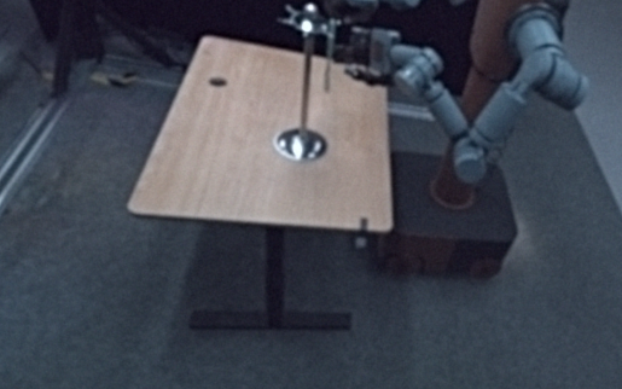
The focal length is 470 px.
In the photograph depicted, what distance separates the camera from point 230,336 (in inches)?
68.47

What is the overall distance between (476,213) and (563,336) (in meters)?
0.639

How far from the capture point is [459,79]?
276.1 centimetres

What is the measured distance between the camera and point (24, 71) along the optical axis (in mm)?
2615

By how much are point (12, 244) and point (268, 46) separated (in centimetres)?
139.0

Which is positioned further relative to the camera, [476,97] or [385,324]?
[385,324]

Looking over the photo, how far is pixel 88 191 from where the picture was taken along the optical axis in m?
2.158

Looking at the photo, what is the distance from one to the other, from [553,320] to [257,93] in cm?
141.1

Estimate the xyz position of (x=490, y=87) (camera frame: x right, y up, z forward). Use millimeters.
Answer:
(572, 340, 1395)

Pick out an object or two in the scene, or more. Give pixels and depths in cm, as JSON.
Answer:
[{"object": "utensil stand", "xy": [302, 143], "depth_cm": 147.2}]

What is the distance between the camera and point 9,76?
2.583 metres

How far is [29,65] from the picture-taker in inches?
104.24

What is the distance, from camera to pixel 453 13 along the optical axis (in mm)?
2483

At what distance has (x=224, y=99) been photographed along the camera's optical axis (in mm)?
1616

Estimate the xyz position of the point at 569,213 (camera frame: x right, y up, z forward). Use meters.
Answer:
(1.362, -0.097, 2.190)

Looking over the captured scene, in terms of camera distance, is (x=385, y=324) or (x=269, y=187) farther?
(x=385, y=324)

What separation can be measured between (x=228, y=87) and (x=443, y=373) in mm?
1181
